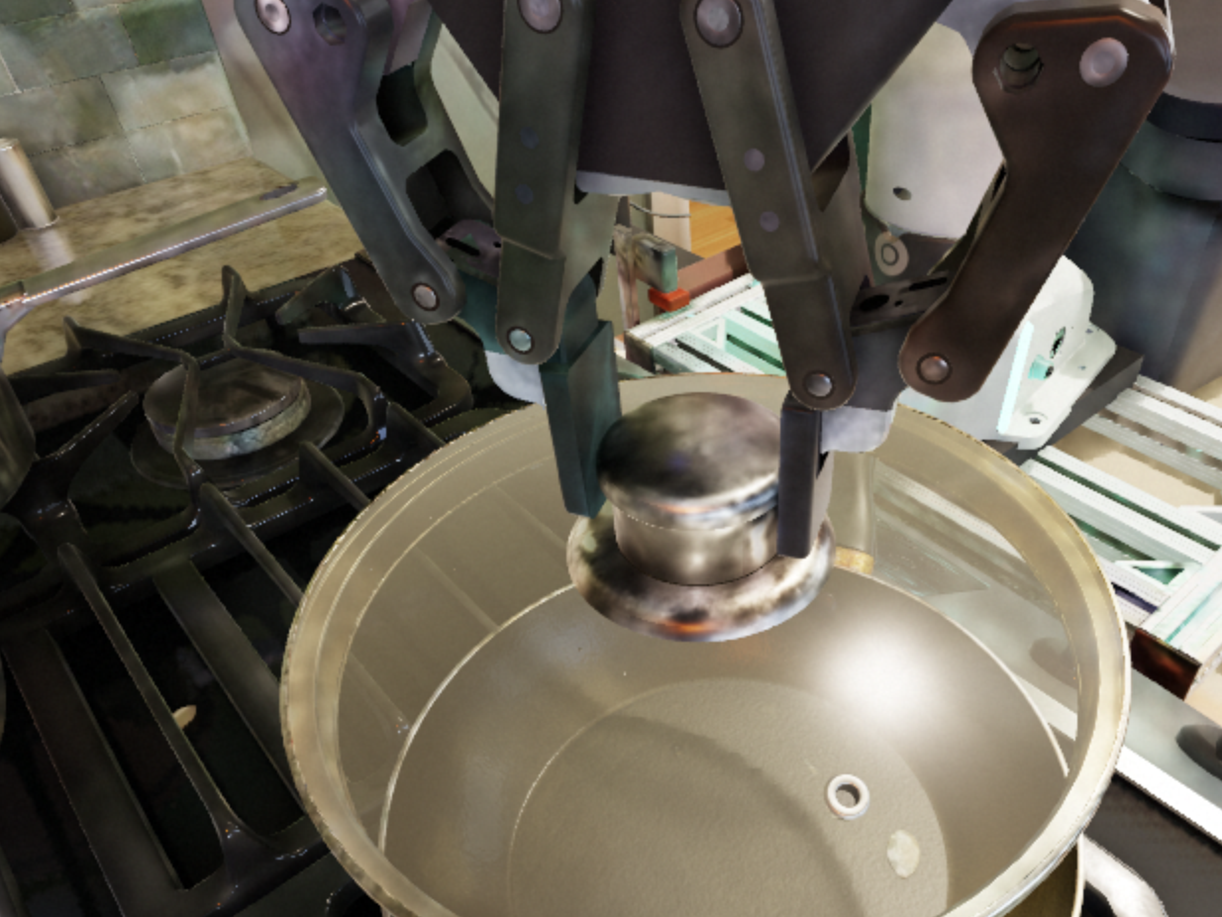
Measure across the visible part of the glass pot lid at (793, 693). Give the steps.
Physical size ≈ 18.1 cm
Endpoints: (279, 693), (1130, 693)
Size in pixels = 1130 - 279 = 851 px
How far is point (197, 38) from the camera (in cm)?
87.2
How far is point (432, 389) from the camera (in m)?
0.58
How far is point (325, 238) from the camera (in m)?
0.80
